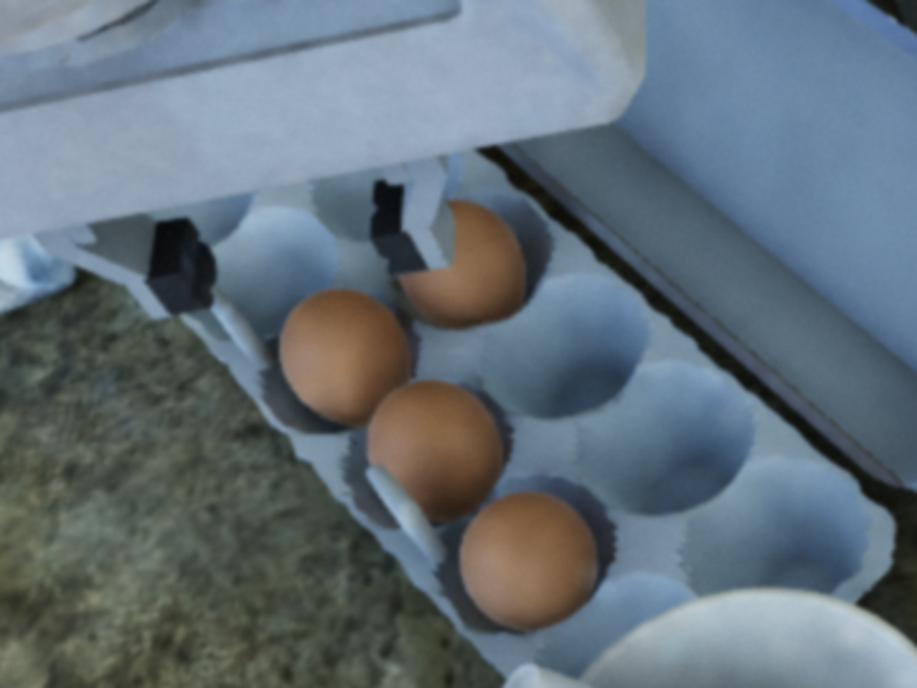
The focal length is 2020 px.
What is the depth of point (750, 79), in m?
0.580
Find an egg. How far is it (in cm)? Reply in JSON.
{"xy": [544, 564], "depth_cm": 52.0}
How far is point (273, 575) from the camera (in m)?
0.600
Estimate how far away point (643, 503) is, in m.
0.578
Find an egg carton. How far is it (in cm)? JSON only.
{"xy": [791, 171], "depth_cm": 57.4}
